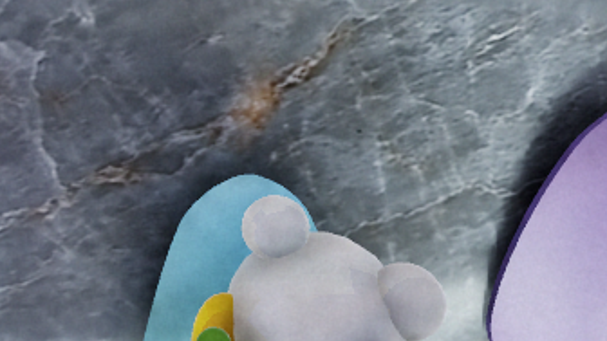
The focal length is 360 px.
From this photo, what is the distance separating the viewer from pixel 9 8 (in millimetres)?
85

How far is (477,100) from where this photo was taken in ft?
0.387

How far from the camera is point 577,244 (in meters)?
0.119

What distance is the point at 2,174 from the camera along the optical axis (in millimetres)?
90

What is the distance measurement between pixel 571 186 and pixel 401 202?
0.141 feet

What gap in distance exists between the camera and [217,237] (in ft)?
0.312

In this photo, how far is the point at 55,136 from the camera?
92mm

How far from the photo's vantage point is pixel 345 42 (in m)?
0.107

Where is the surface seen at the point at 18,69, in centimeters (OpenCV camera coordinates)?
(-8.2, -2.9, 8.8)

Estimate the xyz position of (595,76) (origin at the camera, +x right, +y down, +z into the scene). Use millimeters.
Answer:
(80, -27, 125)

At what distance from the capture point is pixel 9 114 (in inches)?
3.48

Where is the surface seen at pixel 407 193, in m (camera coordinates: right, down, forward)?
(0.028, 0.007, 0.117)

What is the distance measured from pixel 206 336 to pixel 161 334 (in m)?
0.052

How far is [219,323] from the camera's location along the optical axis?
62 mm

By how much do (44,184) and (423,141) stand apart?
11.3 cm
